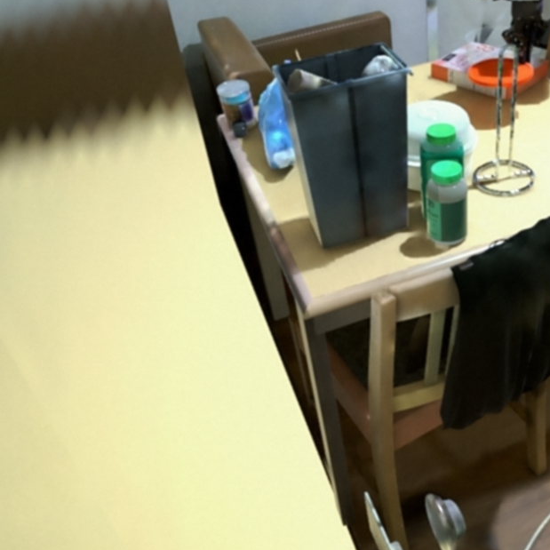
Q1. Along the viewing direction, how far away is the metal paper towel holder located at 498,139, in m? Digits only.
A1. 1.42

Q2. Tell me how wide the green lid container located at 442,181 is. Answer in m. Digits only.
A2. 0.08

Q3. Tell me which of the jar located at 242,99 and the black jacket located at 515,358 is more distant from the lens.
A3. jar

